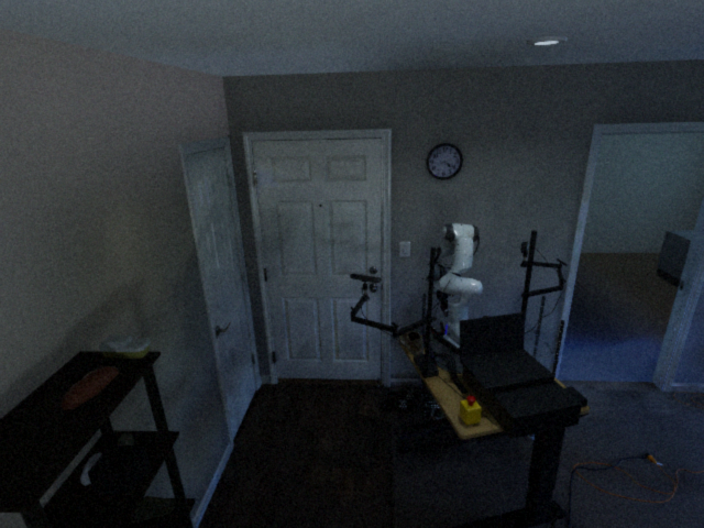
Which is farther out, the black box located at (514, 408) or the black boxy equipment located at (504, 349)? black boxy equipment
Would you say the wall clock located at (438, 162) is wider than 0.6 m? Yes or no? No
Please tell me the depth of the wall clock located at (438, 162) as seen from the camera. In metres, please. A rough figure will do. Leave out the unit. 2.8
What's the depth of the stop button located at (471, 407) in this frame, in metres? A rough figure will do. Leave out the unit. 1.8
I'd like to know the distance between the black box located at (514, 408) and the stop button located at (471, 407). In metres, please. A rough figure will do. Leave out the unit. 0.2
